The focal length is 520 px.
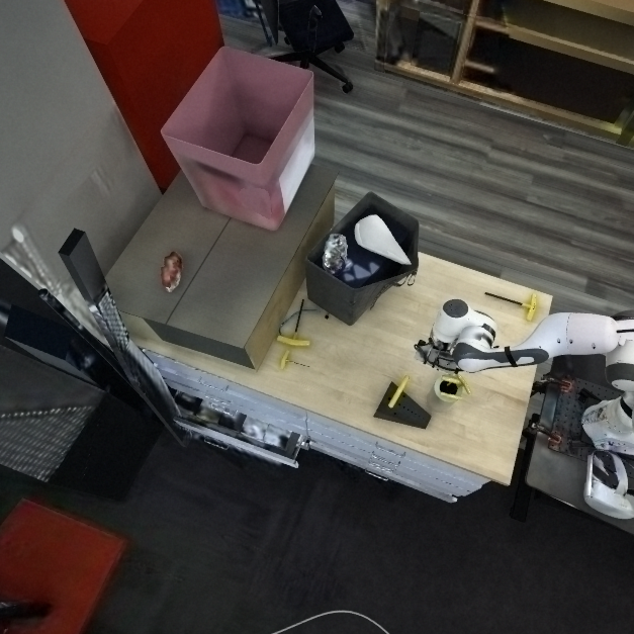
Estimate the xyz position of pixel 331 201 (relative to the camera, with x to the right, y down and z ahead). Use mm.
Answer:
(58, -463, 2079)

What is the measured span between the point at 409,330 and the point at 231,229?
79.2cm

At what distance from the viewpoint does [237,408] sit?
232.3 centimetres

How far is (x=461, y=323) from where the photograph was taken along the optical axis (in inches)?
57.12

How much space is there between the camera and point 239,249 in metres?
1.837

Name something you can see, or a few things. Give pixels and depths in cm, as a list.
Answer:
- pink translucent plastic bin [268, 121]: 196.1 cm
- drawer [421, 467]: 205.7 cm
- dark fabric bin [317, 285]: 194.7 cm
- gray cylinder [437, 403]: 183.2 cm

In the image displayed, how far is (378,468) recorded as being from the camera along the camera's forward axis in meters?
2.372

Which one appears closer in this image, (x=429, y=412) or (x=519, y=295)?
(x=429, y=412)

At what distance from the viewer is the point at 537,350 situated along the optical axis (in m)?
1.317

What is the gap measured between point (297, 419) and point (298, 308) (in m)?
0.452

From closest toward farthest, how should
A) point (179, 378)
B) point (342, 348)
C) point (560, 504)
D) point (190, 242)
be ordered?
point (190, 242)
point (342, 348)
point (179, 378)
point (560, 504)

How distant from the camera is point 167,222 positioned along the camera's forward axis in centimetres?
189.0

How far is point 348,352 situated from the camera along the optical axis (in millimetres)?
2020

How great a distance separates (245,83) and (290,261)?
65.4 centimetres

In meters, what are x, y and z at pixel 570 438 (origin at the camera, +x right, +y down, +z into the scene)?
(0.921, 0.441, 1.819)

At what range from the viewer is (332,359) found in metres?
2.009

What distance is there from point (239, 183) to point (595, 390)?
4.895 feet

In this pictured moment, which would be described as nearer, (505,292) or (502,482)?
(502,482)
